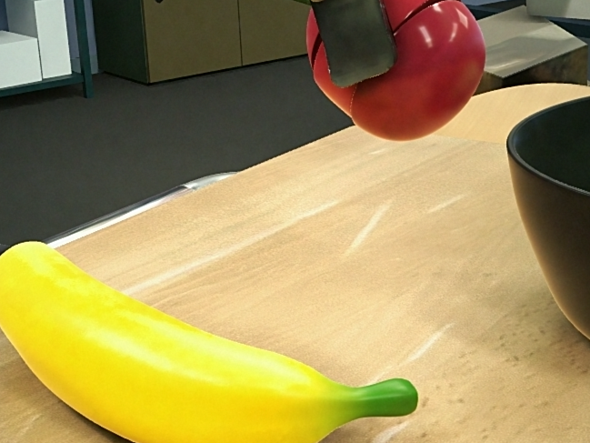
The yellow banana located at (101, 354) sits 34.7 centimetres from the camera.
The point at (245, 358) lies at a distance from the yellow banana located at (101, 354) of about 4.2 centimetres.
In this image, the depth of the red radish located at (456, 42) is roughly 37.4 centimetres.
The point at (513, 124) has a depth from the camera of 108.8 centimetres.
